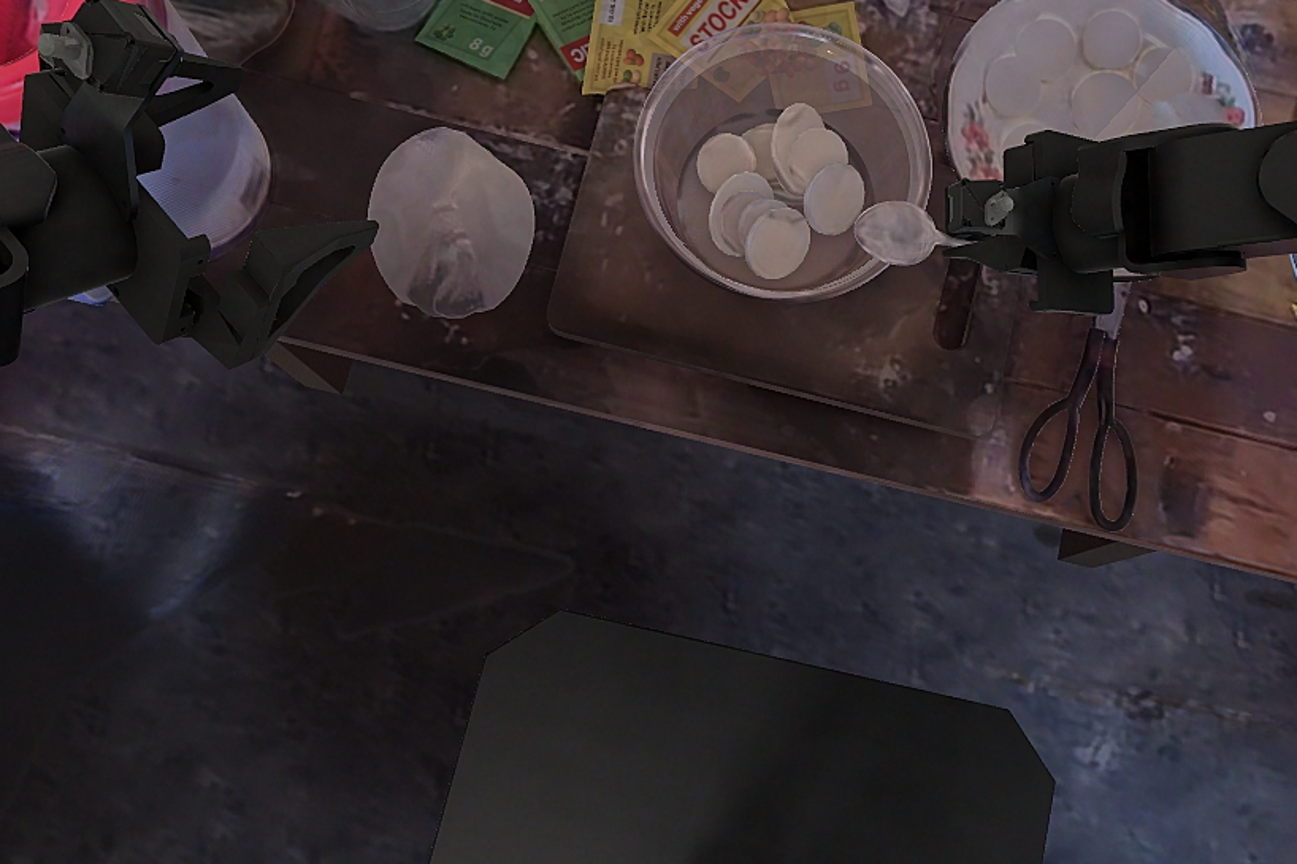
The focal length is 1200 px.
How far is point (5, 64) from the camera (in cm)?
54.5
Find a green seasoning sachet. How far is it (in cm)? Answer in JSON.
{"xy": [487, 21], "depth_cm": 82.1}
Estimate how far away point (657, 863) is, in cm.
119.8
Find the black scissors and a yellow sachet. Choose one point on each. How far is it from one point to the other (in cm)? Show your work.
Black scissors: at (1107, 347), depth ≈ 80.7 cm
Yellow sachet: at (620, 57), depth ≈ 82.2 cm
Gap across the image ≈ 38.5 cm
Depth gap = 82.2 − 80.7 = 1.5 cm
Distance = √(gap across the image² + depth gap²) = √(38.5² + 1.5²) = 38.5 cm
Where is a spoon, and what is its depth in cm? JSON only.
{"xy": [912, 235], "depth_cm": 70.8}
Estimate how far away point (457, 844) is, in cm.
118.4
